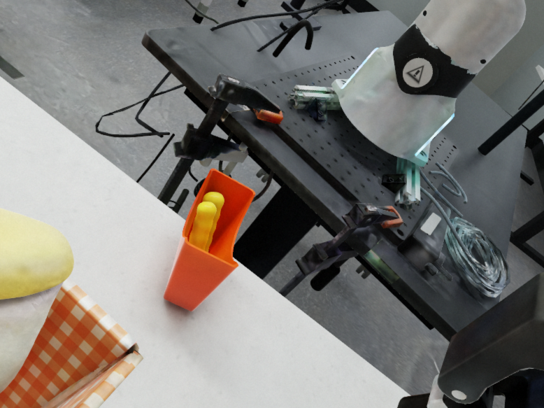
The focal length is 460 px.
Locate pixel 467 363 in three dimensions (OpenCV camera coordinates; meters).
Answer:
(0.071, 0.058, 0.170)

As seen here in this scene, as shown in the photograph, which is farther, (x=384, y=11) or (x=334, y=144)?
(x=384, y=11)

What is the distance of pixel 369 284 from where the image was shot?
1.933m

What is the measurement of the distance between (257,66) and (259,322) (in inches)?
19.75

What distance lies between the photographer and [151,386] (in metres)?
0.266

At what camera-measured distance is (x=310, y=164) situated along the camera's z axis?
2.037 feet

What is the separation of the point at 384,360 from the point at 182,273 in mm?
1567

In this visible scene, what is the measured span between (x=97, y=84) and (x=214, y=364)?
177.8 cm

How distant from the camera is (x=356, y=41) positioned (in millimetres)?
1134

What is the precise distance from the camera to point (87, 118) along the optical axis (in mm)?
1679

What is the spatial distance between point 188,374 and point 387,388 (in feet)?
0.559

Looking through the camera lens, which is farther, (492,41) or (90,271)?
(492,41)

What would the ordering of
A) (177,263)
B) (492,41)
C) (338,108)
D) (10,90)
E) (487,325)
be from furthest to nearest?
(338,108) → (492,41) → (10,90) → (177,263) → (487,325)

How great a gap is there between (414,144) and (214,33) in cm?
35.5

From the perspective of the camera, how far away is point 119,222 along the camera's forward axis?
33.1 cm

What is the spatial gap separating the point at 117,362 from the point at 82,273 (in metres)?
0.134

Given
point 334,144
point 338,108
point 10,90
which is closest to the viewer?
point 10,90

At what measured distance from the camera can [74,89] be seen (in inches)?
68.69

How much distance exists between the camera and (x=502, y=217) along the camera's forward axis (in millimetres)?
881

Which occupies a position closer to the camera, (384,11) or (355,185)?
(355,185)

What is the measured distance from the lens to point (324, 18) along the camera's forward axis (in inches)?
43.94

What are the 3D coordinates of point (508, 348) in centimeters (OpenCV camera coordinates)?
(7.9, 4.9, 15.7)

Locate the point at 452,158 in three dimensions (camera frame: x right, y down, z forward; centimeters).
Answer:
(35.0, -8.8, 90.5)
